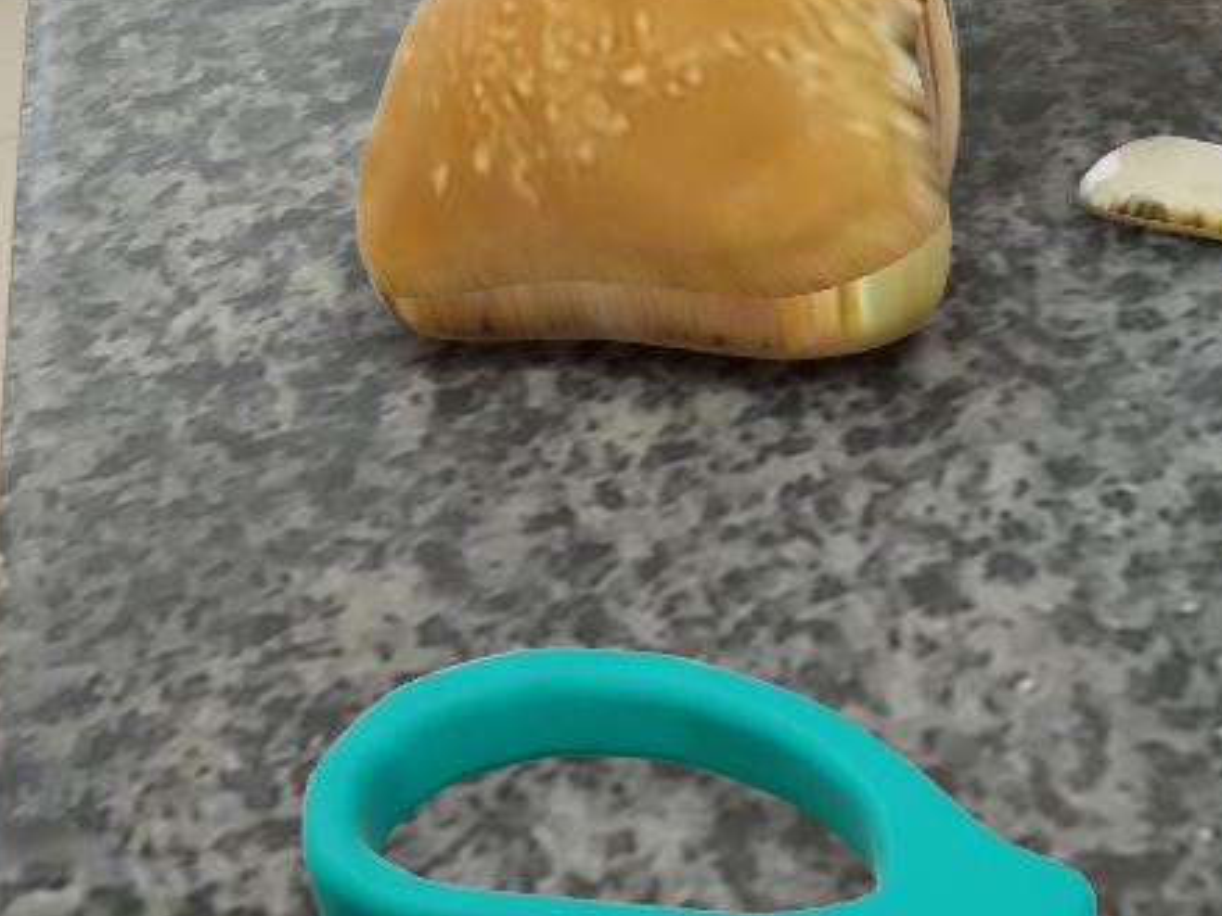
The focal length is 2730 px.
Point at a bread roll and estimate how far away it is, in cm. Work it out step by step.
Location: (686, 79)
Opposite edges: (395, 52), (960, 86)
Apparent size = √((960 - 395)² + (86 - 52)²) = 566 px
Real size ≈ 8.5 cm
Depth = focal length · real size / apparent size = 2730 · 8.5 / 566 = 41.0 cm
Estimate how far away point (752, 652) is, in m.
0.344
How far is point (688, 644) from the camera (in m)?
0.347
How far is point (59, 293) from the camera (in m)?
0.447
